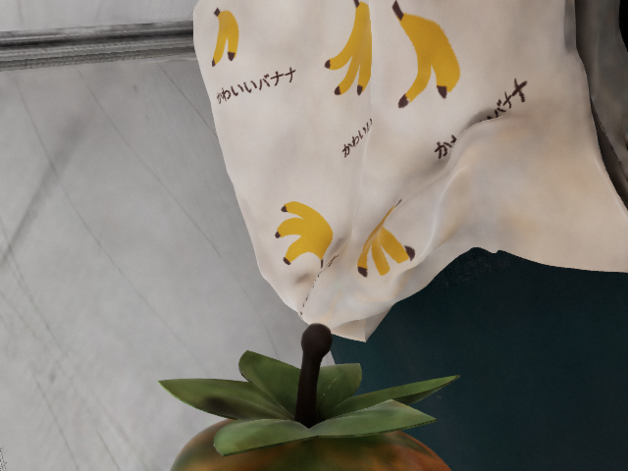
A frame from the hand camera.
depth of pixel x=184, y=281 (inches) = 23.5
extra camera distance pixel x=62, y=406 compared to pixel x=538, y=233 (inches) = 12.3
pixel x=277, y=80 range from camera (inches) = 15.3
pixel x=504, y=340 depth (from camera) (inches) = 13.7
